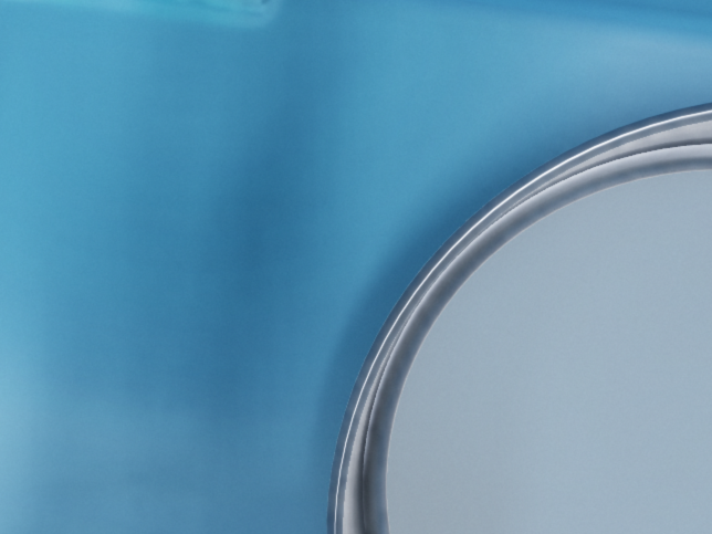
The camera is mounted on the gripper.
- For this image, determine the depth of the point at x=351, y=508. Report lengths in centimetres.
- The depth is 18.4cm.
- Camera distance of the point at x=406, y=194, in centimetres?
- Around 20.4cm.
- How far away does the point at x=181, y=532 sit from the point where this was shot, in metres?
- Estimated at 0.208m.
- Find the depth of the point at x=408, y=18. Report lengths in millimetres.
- It's 203mm away.
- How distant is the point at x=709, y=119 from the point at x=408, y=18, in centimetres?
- Close to 6.8cm.
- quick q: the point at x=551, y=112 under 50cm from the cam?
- Yes
